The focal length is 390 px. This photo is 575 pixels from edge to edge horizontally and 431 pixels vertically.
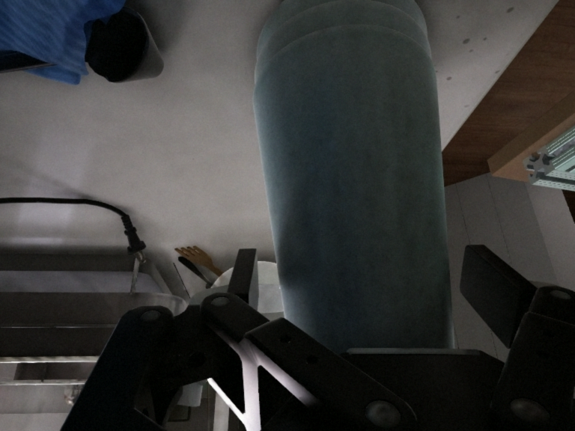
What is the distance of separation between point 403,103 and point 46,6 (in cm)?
14.8

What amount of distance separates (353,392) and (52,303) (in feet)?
1.402

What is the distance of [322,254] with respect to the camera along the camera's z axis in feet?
0.432

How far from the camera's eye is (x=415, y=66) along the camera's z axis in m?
0.159

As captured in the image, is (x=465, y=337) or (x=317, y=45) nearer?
(x=317, y=45)

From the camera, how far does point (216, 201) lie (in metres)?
0.354

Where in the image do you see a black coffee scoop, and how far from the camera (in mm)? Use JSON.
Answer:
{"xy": [129, 36], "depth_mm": 195}

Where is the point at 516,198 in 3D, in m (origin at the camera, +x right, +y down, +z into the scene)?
(1.073, -0.079, 1.852)

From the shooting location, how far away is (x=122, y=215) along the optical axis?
360 millimetres

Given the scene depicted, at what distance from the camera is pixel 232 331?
98 millimetres

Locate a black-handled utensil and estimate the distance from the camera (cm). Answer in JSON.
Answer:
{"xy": [192, 266], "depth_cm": 49.5}

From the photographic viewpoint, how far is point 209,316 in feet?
0.348

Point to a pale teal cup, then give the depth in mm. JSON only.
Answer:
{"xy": [374, 222], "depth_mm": 130}

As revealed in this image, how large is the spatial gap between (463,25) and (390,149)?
104 millimetres

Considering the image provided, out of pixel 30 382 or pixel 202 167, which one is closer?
pixel 202 167

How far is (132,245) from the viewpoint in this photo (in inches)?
15.05

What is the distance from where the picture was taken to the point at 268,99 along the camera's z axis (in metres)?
0.168

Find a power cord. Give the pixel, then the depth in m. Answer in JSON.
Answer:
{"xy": [130, 230], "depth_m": 0.373}

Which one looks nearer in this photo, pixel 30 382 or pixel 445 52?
pixel 445 52

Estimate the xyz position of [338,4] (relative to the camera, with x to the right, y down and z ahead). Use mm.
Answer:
(21, -88, 163)
